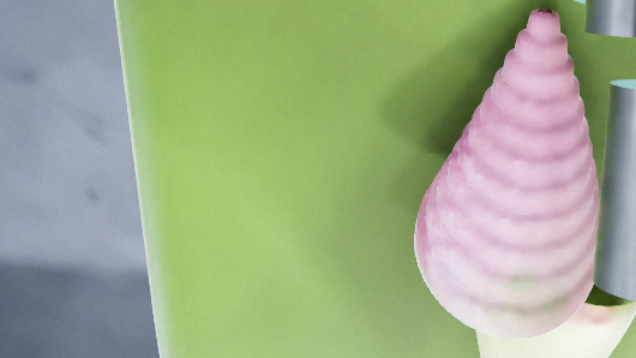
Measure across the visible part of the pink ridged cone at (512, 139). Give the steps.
Physical span ≈ 6.5 cm
Edges: (498, 337), (520, 30)
Span in the image = √((520 - 498)² + (337 - 30)²) = 308 px
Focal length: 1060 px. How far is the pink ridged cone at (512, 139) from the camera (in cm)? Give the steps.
Distance from the camera = focal length × physical span / span in the image = 1060 × 6.5 / 308 = 22.4 cm
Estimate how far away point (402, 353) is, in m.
0.31
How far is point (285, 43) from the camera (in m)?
0.23
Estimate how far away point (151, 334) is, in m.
1.72
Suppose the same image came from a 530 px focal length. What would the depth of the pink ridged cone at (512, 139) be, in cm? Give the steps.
Distance from the camera = focal length × physical span / span in the image = 530 × 6.5 / 308 = 11.2 cm
